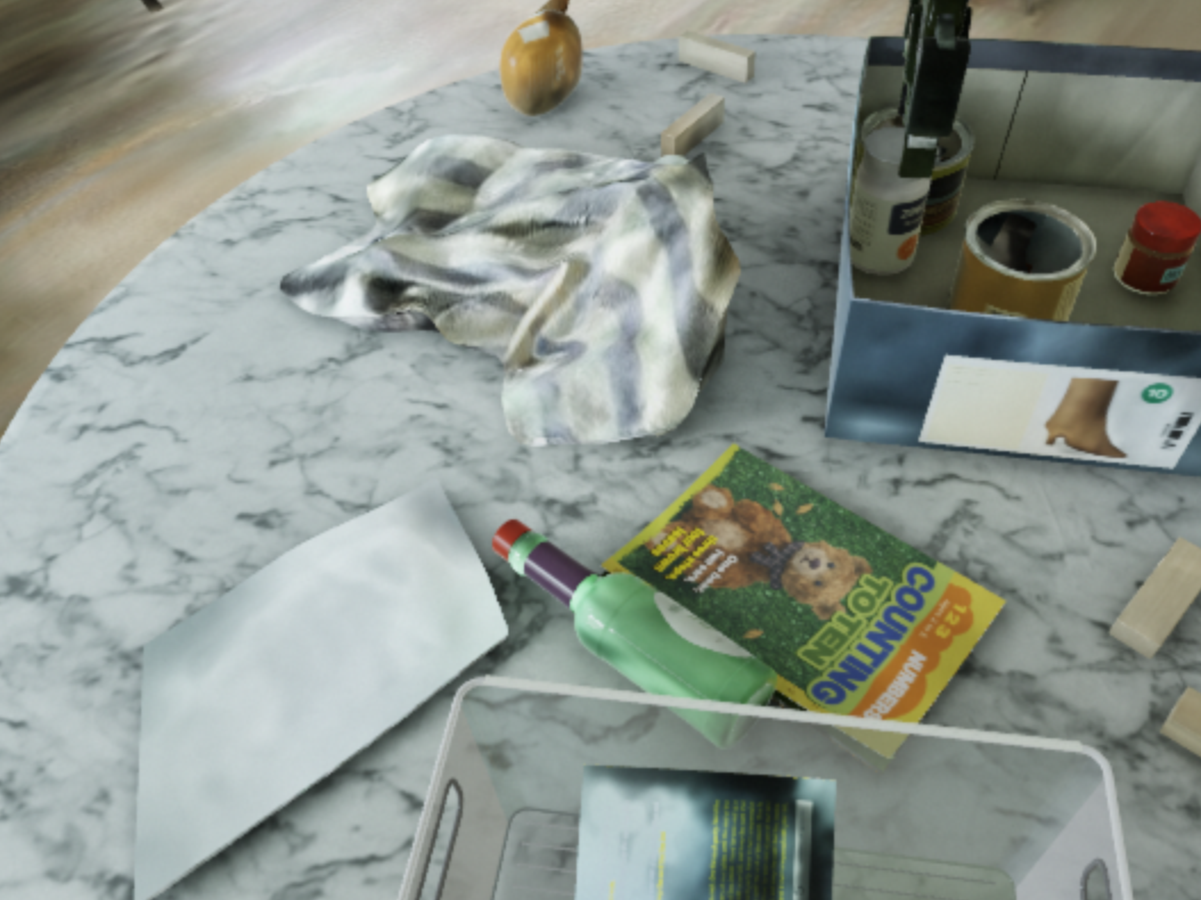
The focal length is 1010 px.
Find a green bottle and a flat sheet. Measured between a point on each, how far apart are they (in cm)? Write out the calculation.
Green bottle: at (602, 609), depth ≈ 52.8 cm
Flat sheet: at (256, 739), depth ≈ 52.4 cm
Gap across the image ≈ 19.2 cm
Depth gap = 52.8 - 52.4 = 0.4 cm
Distance = √(gap across the image² + depth gap²) = √(19.2² + 0.4²) = 19.2 cm
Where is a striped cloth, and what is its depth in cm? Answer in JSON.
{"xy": [552, 249], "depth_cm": 72.4}
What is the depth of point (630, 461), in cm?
65.0
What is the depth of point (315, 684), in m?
0.541
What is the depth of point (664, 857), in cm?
40.9
